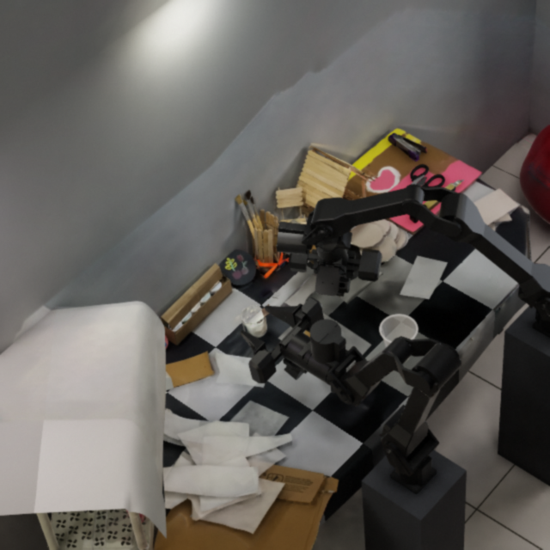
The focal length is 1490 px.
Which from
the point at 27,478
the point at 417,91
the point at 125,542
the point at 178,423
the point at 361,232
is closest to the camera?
the point at 27,478

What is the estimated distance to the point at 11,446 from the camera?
2543 mm

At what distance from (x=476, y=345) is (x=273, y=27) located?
2.493ft

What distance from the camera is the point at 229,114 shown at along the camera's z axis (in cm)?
289.6

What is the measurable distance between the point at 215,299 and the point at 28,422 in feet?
2.048

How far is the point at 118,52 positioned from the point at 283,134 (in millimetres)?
610

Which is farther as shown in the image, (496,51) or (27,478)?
(496,51)

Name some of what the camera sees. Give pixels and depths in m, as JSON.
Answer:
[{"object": "large white sheet", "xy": [100, 438], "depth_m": 2.536}]

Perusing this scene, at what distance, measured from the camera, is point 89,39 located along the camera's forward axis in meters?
2.478

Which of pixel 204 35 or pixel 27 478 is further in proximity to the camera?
pixel 204 35

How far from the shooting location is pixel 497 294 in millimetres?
3069

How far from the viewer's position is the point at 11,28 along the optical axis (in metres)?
2.324

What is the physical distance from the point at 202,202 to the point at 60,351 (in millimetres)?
470

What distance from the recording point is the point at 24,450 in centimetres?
253.3

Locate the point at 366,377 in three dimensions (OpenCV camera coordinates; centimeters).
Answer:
(16.2, 18.2, 263.7)

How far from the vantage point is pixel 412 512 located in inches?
107.71

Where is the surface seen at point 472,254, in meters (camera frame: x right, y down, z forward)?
(0.417, -0.043, 3.147)

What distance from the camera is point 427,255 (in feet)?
10.352
